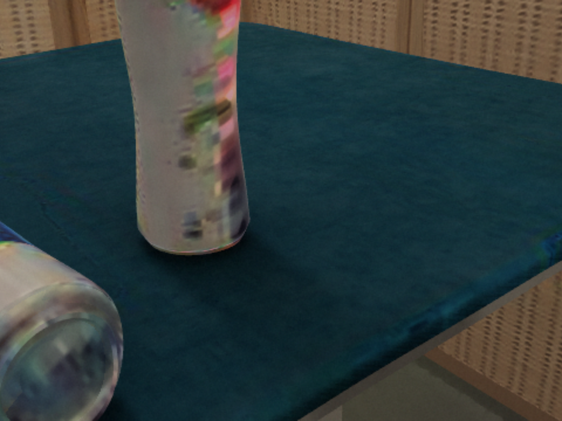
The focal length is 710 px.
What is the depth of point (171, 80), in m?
0.363
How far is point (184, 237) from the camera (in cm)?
39.9
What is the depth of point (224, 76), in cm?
37.5
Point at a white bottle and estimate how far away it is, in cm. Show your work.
Position in the image: (198, 160)
Endpoints: (134, 128), (237, 124)
Apparent span = √((237 - 134)² + (128 - 124)²) = 103 px
Physical span ≈ 5.6 cm
Distance = focal length × physical span / apparent span = 710 × 5.6 / 103 = 38.6 cm
